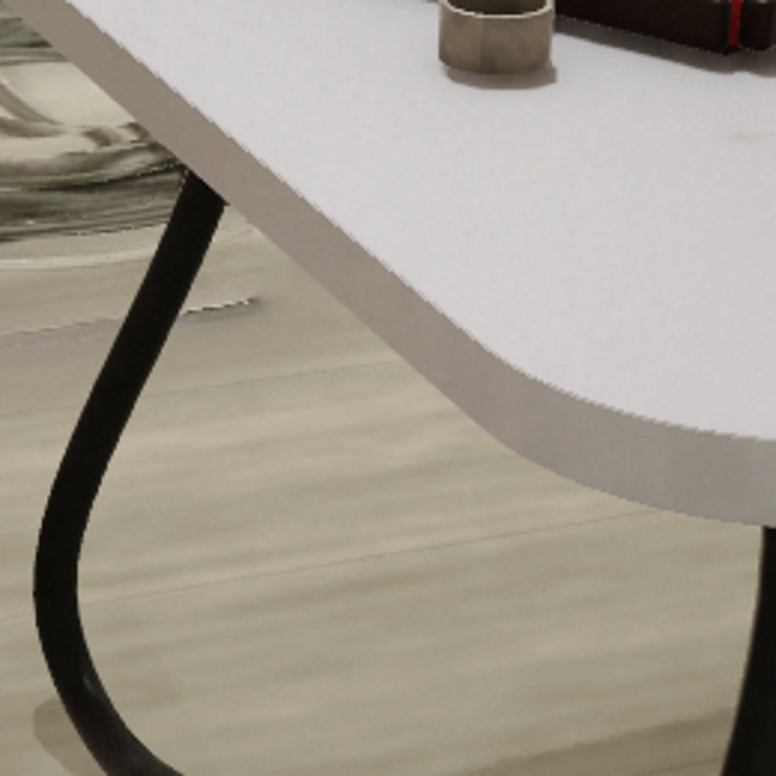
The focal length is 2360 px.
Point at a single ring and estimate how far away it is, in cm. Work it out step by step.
Position in the image: (514, 40)
Endpoints: (439, 29), (552, 29)
Span in pixels = 552 - 439 = 113 px
Physical span ≈ 2.5 cm
Depth = focal length × physical span / span in pixels = 2360 × 2.5 / 113 = 52.2 cm
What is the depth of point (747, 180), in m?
0.468
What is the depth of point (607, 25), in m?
0.550
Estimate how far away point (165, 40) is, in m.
0.545
